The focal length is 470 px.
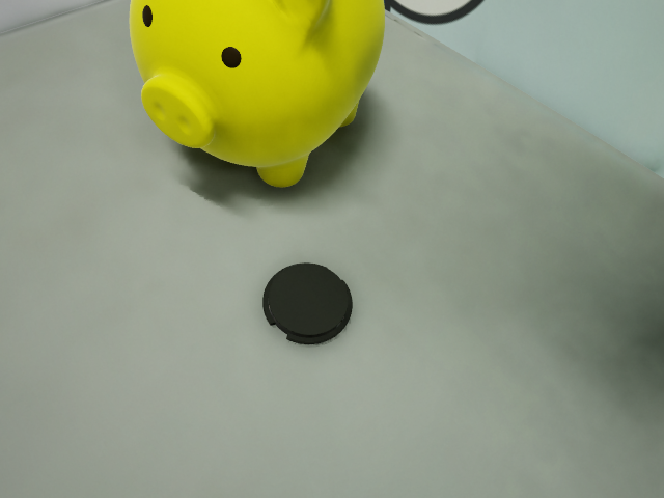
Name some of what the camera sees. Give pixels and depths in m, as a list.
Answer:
- black stopper [287, 296]: 0.177 m

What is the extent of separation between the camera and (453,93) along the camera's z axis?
266 mm

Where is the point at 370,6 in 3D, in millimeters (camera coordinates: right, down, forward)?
(14, -89, 173)

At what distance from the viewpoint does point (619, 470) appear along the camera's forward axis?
0.532ft

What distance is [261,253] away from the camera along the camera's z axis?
0.632 ft

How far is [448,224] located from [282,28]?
0.366ft

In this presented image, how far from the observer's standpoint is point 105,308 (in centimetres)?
17.2

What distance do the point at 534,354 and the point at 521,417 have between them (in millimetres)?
27

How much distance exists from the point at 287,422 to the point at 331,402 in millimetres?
16

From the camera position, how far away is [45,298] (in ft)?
0.561

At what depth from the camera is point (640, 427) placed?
171 millimetres

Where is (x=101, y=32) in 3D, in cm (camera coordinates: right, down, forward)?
(-12.7, -11.9, 25.8)

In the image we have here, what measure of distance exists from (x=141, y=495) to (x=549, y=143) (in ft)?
0.801

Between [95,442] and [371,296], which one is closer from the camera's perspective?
[95,442]

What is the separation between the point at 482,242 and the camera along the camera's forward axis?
8.25 inches

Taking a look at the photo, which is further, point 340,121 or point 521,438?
point 340,121

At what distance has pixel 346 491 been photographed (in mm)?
148

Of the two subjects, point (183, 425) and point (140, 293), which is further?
point (140, 293)
